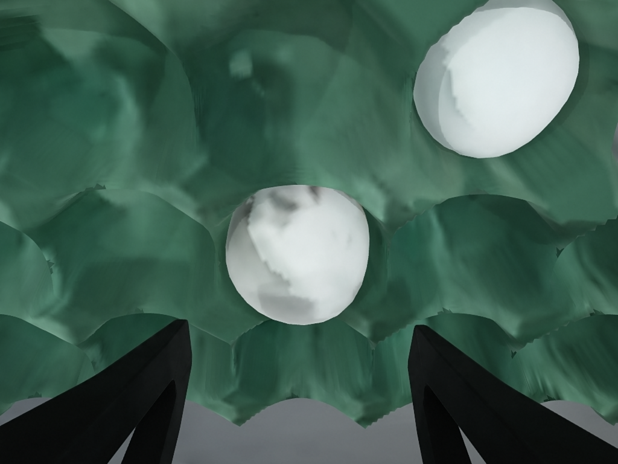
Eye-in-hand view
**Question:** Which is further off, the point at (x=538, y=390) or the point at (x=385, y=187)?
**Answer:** The point at (x=538, y=390).

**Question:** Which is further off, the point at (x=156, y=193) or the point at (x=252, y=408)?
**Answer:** The point at (x=252, y=408).

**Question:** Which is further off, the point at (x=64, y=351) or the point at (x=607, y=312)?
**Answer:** The point at (x=64, y=351).

